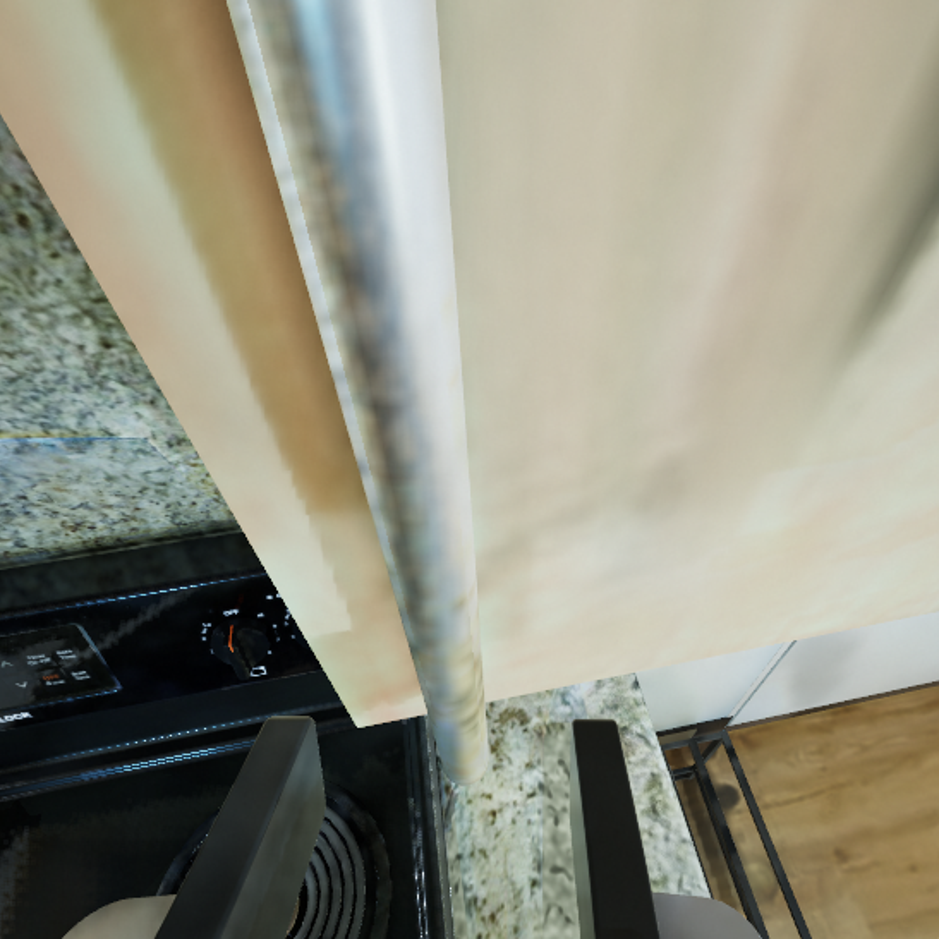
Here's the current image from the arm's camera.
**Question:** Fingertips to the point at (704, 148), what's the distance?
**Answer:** 10.1 centimetres.

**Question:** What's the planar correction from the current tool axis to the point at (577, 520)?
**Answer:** Right by 2.6 centimetres / up by 2.1 centimetres.

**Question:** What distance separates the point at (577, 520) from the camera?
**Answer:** 13.8 centimetres.

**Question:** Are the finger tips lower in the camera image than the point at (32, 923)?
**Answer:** No.

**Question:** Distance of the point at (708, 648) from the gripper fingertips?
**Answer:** 14.1 centimetres.

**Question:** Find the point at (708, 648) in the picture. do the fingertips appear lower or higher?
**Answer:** Lower.

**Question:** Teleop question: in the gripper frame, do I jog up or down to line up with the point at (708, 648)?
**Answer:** Down.

